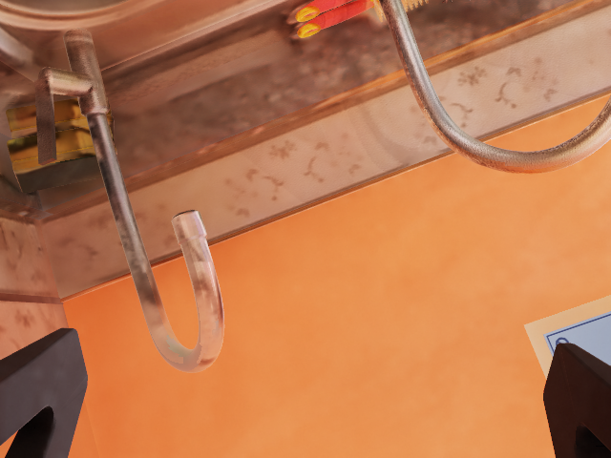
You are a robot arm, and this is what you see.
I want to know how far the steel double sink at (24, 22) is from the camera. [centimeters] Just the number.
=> 56.1
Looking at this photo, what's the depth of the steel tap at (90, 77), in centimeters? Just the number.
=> 57.7
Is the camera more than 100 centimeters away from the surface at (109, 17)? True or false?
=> False
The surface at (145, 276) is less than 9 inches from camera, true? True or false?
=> False
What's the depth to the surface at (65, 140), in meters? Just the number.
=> 0.640
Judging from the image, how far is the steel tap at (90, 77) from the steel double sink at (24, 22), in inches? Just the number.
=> 2.9
